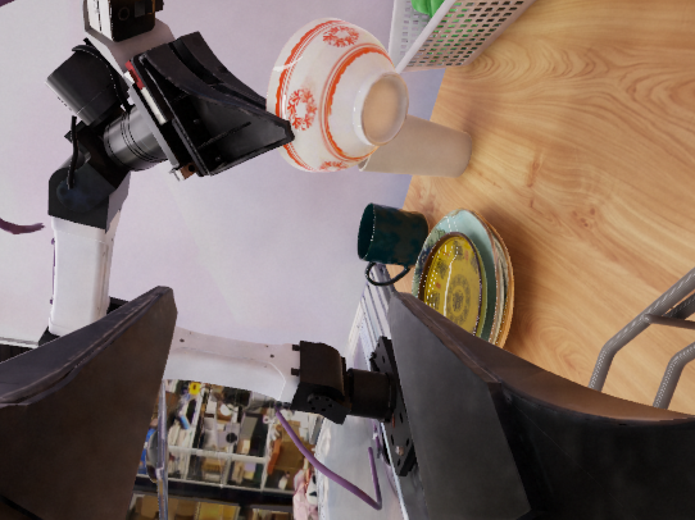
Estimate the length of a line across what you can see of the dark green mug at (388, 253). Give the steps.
Actual span ~ 12.1 cm
Endpoints: (382, 286), (398, 207)
Span in pixels = sqrt((398 - 382)**2 + (286 - 207)**2) = 81 px
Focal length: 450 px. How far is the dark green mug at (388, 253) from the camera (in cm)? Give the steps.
Depth = focal length * actual span / span in pixels = 450 * 12.1 / 81 = 67.2 cm
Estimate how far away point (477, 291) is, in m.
0.444
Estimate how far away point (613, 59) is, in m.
0.353
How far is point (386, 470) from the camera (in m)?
0.644
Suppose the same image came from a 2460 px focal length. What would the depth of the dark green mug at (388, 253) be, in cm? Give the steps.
Depth = focal length * actual span / span in pixels = 2460 * 12.1 / 81 = 367.5 cm
